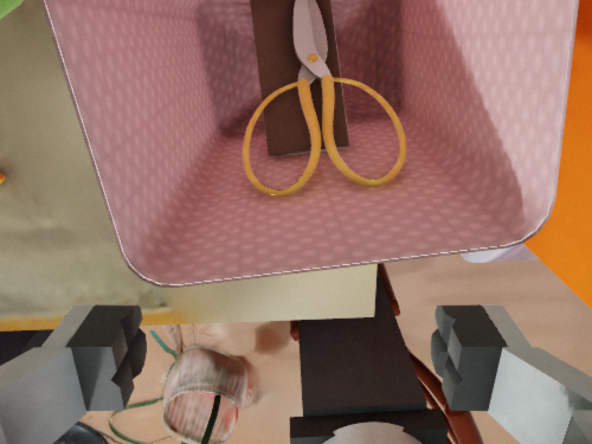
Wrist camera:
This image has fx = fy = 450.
From the viewpoint of this photo, the surface at <317, 177> is 35 centimetres away.
Measured point to point, the small woven basket @ <188, 414> and the gold handled scissors @ <308, 14> are 142 centimetres apart.
From the lens, the small woven basket @ <188, 414> is about 149 centimetres away.
Of the gold handled scissors @ <308, 14> and the surface at <47, 390>, the camera is closer to the surface at <47, 390>.
The camera is separated from the surface at <514, 13> by 24 centimetres.
The depth of the surface at <224, 400> is 157 centimetres.
